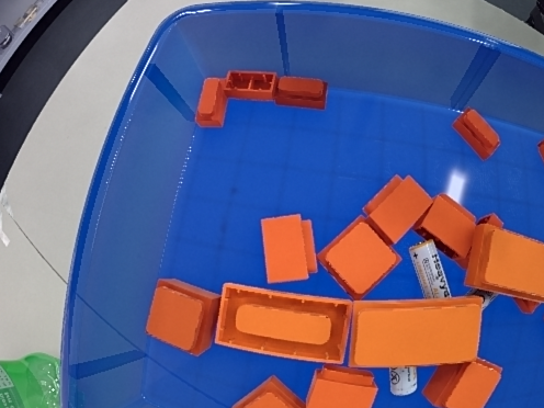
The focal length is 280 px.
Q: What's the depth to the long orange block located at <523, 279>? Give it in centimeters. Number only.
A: 9.8
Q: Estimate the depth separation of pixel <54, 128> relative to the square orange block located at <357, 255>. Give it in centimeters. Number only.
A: 7.5
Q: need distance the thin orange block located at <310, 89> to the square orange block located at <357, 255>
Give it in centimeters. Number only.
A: 9.6
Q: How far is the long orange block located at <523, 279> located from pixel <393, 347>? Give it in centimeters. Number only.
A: 7.6
